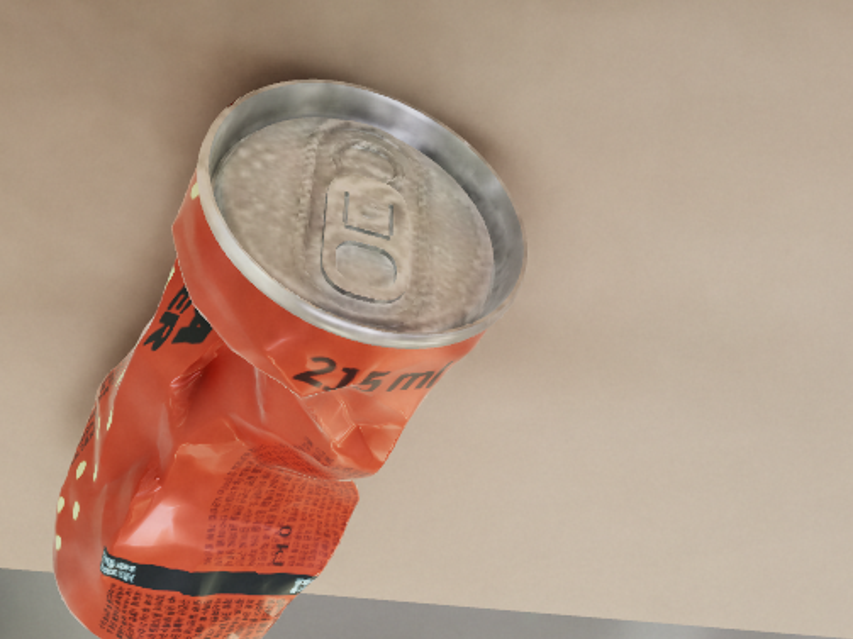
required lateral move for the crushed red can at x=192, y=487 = left
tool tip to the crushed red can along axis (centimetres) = 7.2
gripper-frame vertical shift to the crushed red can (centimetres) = down 7.0
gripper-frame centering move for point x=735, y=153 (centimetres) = right 5.0, down 1.1
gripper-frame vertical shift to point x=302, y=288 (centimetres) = down 1.3
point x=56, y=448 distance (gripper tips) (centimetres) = 18.0
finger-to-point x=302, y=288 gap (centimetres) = 5.1
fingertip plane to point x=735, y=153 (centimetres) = 8.9
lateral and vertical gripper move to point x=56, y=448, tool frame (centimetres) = left 9.2, down 9.8
